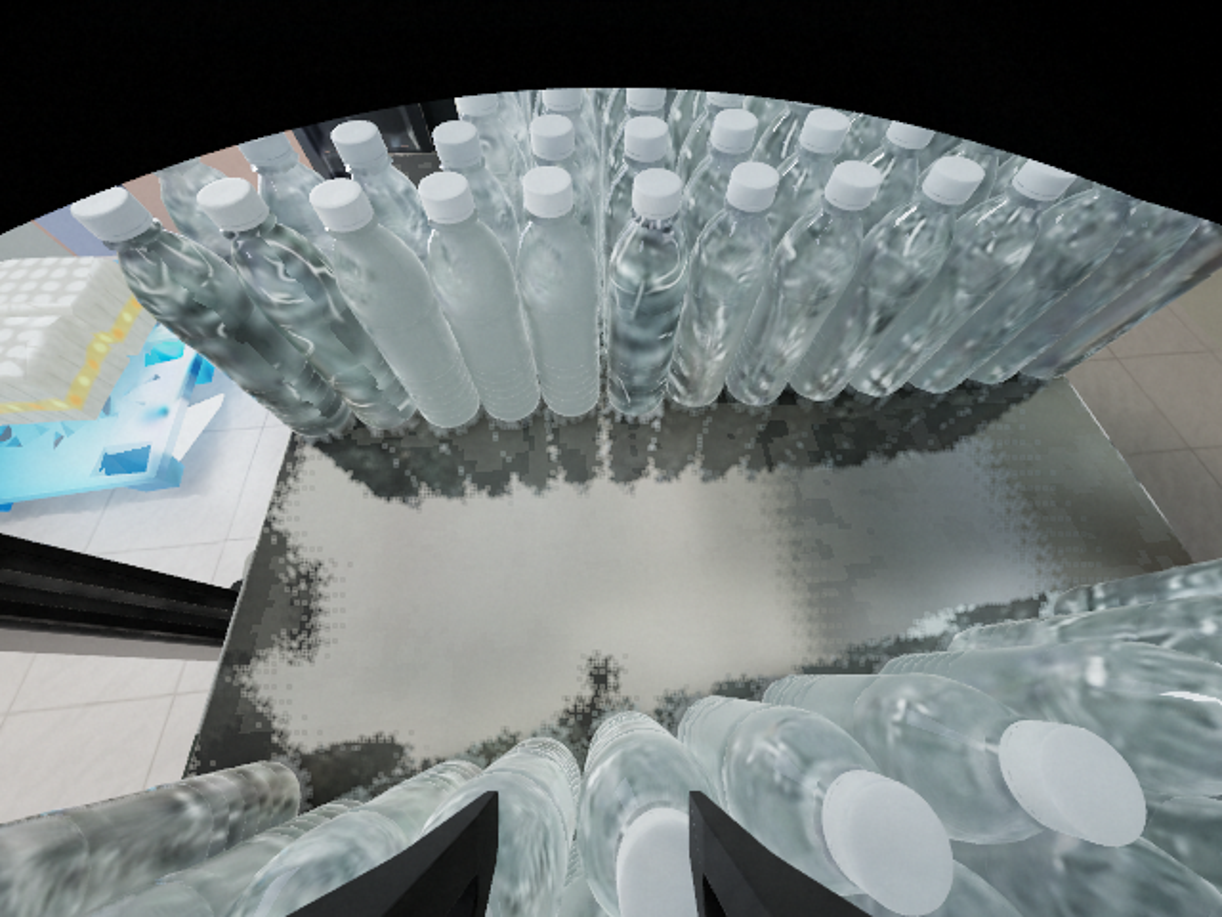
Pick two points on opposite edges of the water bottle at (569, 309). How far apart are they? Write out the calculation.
Real span ~ 5.2 cm
Opposite edges: (527, 318), (597, 304)
Span in the image = sqrt((597 - 527)**2 + (318 - 304)**2) = 71 px
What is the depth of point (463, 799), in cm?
15.4
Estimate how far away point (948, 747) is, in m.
0.150
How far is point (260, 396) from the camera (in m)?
0.341
